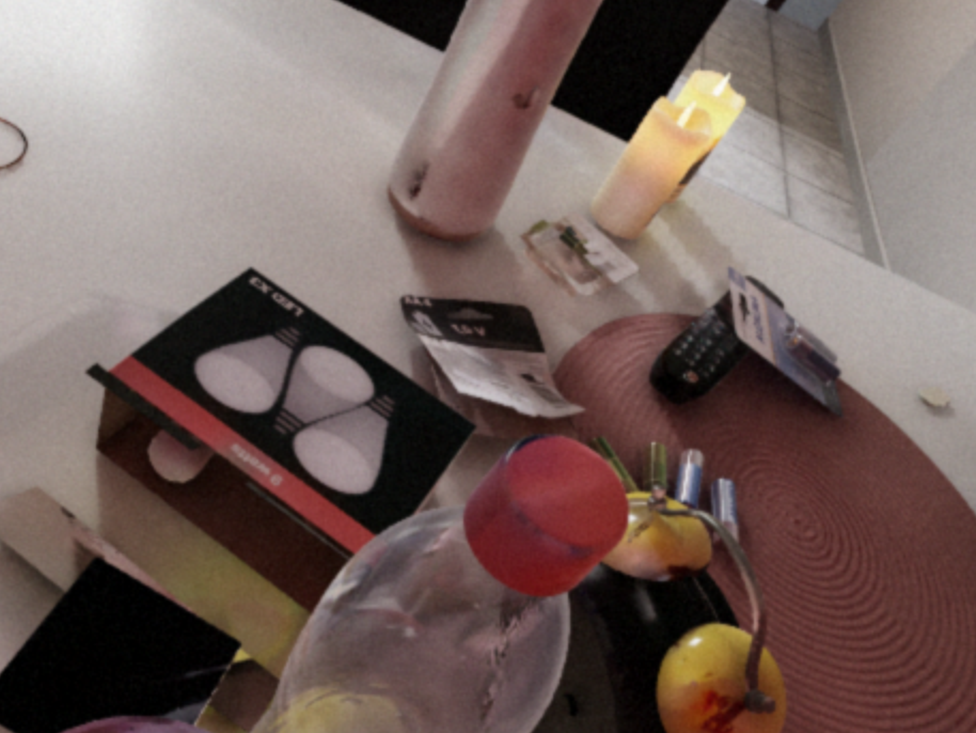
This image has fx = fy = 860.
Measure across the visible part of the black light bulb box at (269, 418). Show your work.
Actual size: about 12.4 cm
Edge pixels: (191, 521), (339, 328)
Size in pixels = sqrt((339 - 191)^2 + (521 - 328)^2) = 243 px
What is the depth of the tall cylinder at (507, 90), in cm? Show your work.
Actual size: about 7.8 cm
Edge pixels: (442, 58), (546, 109)
Size in pixels = sqrt((546 - 442)^2 + (109 - 58)^2) = 116 px
Depth = focal length * actual size / size in pixels = 860 * 7.8 / 116 = 57.8 cm
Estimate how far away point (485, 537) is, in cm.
19.6
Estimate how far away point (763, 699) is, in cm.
29.7
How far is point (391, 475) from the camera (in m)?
0.404
